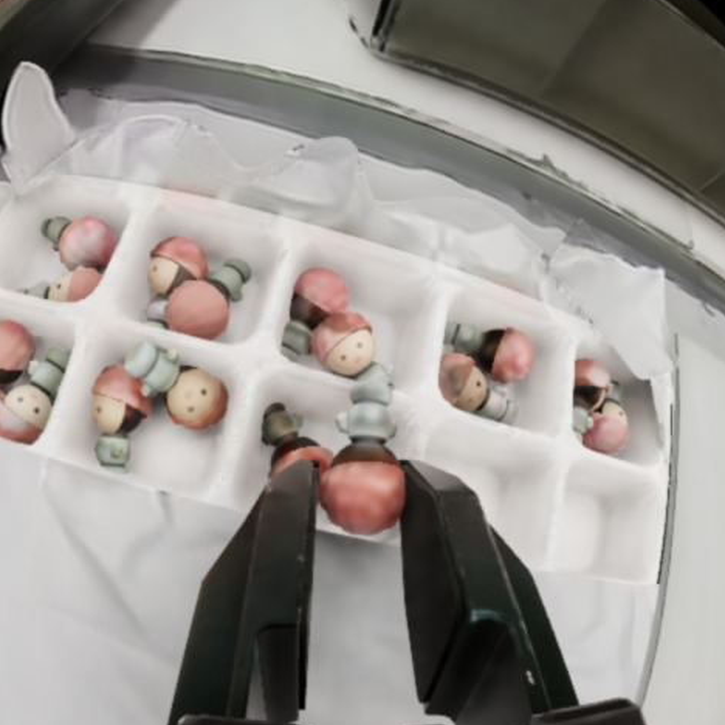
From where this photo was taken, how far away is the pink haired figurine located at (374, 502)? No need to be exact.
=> I'd estimate 9 cm.
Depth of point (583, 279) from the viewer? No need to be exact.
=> Point (583, 279) sits about 15 cm away.
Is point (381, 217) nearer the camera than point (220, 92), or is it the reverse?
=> Closer: point (381, 217)
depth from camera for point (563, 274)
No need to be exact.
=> The depth is 15 cm.
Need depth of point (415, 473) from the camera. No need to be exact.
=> Maybe 9 cm.
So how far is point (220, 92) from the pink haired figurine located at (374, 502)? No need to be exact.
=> About 18 cm apart.
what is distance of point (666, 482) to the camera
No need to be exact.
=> Estimated at 14 cm.
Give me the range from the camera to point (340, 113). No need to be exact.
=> 19 cm or so.
